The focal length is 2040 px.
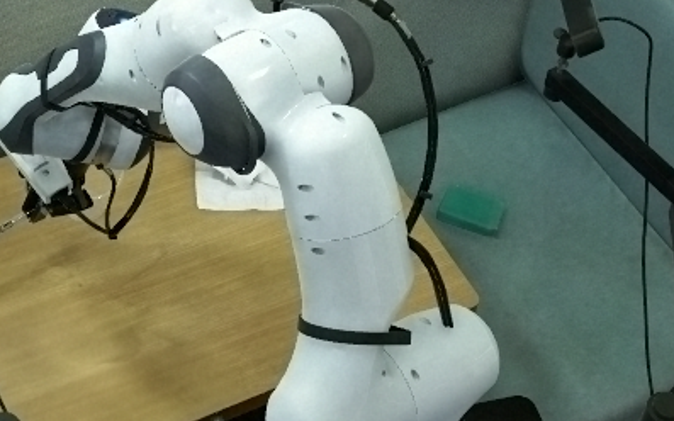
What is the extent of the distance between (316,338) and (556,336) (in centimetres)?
109.9

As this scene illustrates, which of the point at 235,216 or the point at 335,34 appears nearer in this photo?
the point at 335,34

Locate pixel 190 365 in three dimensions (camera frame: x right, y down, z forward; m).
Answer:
(-0.182, 0.193, 2.530)

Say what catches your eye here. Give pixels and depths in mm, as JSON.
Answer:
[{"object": "green block", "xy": [452, 206], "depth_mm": 3085}]

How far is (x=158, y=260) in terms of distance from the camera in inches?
103.36

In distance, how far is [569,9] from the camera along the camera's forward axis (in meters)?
2.353

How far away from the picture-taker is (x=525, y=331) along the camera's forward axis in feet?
9.789

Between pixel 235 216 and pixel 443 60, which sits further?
pixel 443 60

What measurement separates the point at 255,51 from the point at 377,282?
245 millimetres

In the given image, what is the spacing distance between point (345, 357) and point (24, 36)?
3.112ft

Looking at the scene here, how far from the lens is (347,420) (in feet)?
6.348

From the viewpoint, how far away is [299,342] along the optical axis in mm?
1967

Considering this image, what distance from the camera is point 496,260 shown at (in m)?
3.061

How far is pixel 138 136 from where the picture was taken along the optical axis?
2263mm

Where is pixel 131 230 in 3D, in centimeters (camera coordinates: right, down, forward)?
(-26.8, 2.5, 265.1)

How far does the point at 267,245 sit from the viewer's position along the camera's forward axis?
8.732 feet

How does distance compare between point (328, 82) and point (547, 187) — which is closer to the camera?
point (328, 82)

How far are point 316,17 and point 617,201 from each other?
1.294 m
